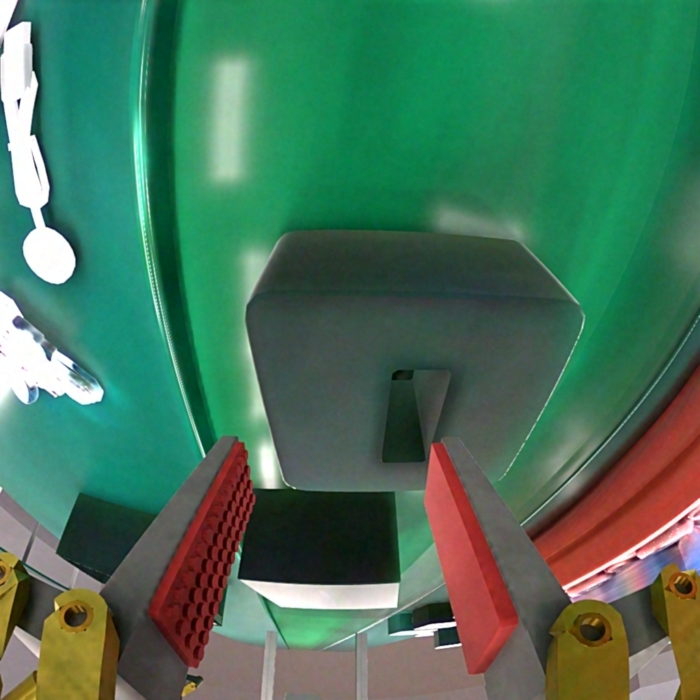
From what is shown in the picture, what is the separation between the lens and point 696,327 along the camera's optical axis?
152 mm

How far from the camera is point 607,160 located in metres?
0.102

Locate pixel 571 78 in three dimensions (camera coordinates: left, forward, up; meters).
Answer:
(-0.082, 0.084, 0.100)

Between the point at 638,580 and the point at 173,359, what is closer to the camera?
the point at 173,359

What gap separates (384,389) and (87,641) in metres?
0.101

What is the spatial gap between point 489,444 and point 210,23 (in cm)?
19.1

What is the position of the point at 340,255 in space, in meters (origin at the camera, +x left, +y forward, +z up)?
(0.003, 0.108, 0.030)

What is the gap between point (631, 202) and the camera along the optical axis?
0.112 m

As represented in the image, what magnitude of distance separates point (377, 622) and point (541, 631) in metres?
1.072

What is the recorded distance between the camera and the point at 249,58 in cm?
8.7

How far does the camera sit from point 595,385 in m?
0.183

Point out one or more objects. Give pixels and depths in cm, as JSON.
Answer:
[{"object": "dark slotted insert", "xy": [494, 380], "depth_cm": 10.9}, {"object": "white watch charger", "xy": [47, 259], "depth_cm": 10.6}]

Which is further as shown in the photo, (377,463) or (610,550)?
(610,550)

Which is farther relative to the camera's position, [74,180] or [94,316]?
[94,316]

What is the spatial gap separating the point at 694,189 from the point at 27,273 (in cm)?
33.2

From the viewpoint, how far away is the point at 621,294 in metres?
0.142

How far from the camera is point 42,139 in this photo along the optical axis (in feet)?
0.268

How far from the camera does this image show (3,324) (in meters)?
0.119
